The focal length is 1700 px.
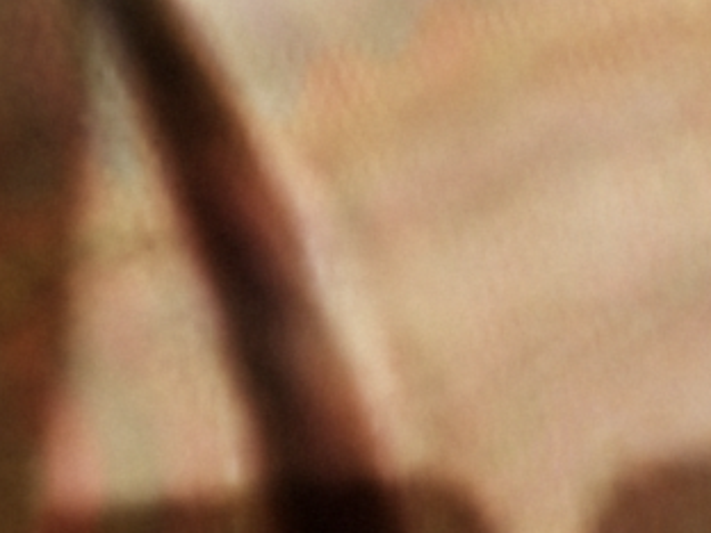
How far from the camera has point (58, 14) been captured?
0.084 m

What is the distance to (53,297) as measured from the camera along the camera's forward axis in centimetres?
8.4

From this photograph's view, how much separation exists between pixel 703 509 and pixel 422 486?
0.80 inches

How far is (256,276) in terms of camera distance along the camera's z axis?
0.089 m

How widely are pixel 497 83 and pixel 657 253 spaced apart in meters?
0.015

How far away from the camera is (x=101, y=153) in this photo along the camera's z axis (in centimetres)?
8.5

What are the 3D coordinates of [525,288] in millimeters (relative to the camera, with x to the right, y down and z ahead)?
(10, 1, 98)

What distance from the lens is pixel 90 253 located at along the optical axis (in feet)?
0.279

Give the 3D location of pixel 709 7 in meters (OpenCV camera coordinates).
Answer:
(0.021, -0.016, 0.104)

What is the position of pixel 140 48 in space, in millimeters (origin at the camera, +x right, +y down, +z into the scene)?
(-11, -11, 86)

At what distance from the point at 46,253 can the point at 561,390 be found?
0.032 meters

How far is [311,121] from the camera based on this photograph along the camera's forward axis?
0.297ft

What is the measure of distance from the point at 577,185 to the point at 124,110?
28 millimetres

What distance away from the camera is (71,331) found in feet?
0.278

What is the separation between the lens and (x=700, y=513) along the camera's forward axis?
0.106 m

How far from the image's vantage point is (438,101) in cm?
9.4
